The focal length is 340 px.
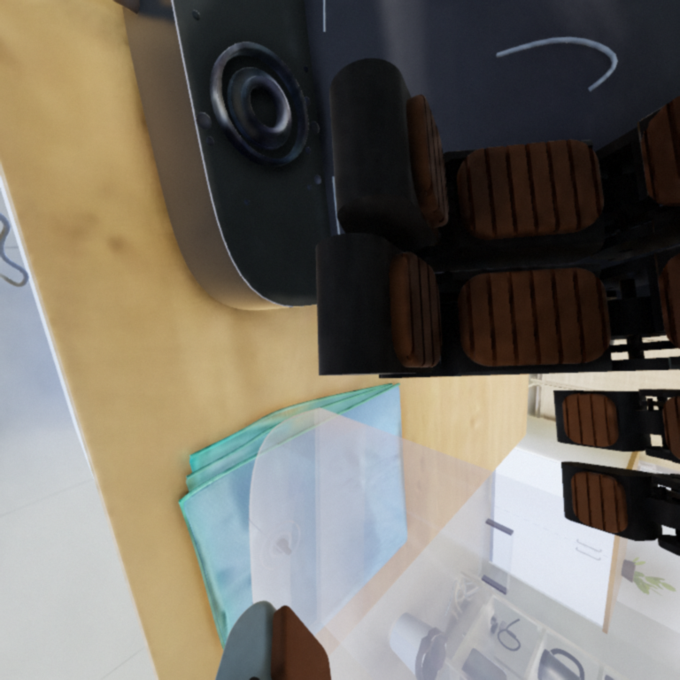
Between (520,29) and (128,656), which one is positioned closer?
(520,29)

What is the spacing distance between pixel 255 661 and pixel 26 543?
1.09m

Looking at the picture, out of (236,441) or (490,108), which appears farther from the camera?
(236,441)

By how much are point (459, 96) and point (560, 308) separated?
0.10 meters

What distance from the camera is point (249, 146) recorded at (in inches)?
5.63

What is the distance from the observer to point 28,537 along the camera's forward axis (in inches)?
31.36

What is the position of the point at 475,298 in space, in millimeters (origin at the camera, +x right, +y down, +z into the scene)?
(25, -8, 64)

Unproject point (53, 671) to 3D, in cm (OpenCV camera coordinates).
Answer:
(-71.8, 83.1, 86.0)

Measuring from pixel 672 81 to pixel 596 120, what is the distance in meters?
0.02

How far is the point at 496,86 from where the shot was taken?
114 mm

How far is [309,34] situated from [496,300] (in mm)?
175

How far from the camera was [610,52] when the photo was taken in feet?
0.30

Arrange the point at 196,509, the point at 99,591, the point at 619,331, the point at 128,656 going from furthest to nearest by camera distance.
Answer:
the point at 128,656, the point at 99,591, the point at 196,509, the point at 619,331

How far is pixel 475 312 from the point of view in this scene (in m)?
0.06

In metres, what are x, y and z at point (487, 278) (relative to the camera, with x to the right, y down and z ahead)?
(0.028, -0.012, 0.065)

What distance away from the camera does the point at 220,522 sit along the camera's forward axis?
212 mm

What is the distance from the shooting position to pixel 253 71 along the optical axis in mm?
143

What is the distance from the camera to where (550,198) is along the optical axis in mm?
64

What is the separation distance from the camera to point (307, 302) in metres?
0.18

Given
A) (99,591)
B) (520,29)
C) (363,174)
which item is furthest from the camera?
(99,591)

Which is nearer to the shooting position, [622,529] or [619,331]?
[619,331]

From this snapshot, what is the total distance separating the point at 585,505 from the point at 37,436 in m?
1.04

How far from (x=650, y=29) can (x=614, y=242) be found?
2.58 inches
